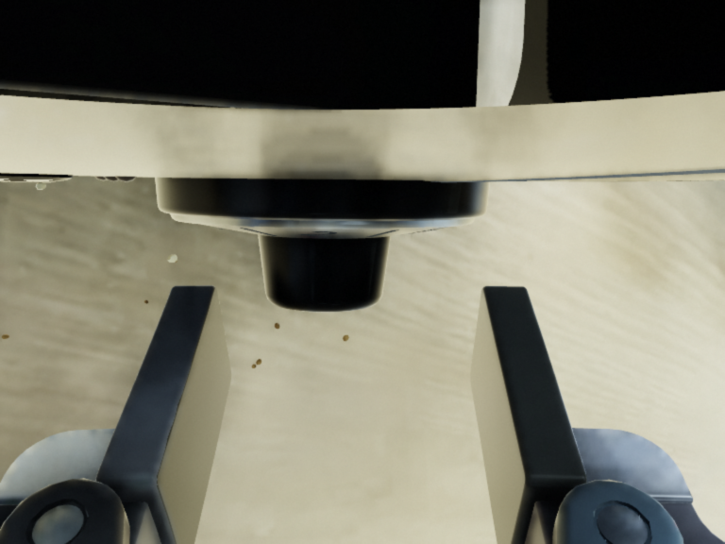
pixel 361,542–pixel 109,435 distance (cm): 11
pixel 619,492 → pixel 159,212 length (cm): 11
pixel 633,377 behind pixel 619,492 (depth) (cm): 16
proximity winner pixel 159,212 vs pixel 117,504: pixel 117,504
